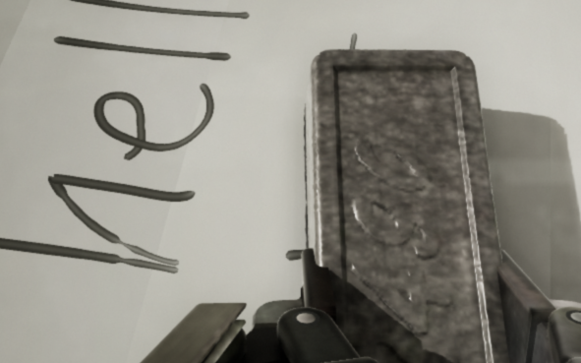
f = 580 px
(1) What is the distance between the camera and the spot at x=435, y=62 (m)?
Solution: 0.177 metres
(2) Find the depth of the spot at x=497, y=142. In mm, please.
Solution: 203 millimetres
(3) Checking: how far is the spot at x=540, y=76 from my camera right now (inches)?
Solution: 8.4 inches
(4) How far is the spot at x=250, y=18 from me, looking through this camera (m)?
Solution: 0.224 metres
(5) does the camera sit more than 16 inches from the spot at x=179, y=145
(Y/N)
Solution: N
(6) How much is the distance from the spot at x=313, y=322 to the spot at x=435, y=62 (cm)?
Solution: 9.5 centimetres
